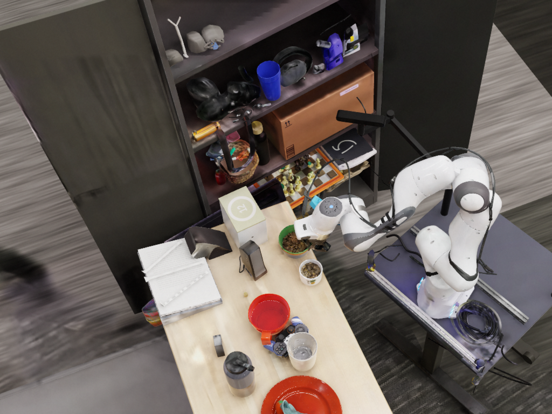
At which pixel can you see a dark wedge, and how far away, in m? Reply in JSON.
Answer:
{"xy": [204, 242], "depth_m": 2.687}

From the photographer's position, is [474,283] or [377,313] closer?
[474,283]

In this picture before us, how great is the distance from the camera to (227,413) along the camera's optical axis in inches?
97.38

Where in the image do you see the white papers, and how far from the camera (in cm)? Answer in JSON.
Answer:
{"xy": [194, 294], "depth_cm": 265.8}

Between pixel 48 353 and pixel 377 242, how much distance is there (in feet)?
5.605

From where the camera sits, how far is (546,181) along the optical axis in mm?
4049

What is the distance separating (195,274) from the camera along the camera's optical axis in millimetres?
2707

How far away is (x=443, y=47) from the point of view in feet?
10.382

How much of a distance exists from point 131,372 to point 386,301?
4.145ft

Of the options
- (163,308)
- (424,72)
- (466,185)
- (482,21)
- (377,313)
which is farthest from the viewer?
(377,313)

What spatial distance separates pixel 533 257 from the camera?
291.6 centimetres

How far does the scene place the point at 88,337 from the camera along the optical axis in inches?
147.56

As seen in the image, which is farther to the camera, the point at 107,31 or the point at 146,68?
the point at 146,68

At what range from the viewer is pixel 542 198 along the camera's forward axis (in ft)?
13.098

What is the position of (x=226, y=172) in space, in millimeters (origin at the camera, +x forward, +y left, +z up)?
(3309, 212, 149)

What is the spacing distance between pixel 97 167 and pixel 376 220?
1691 mm

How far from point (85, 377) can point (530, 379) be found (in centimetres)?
205.0

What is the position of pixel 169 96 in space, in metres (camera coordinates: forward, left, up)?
(2.607, 0.360, 0.373)

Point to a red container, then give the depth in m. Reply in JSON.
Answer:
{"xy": [265, 311], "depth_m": 2.614}

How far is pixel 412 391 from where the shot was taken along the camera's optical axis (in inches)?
136.87
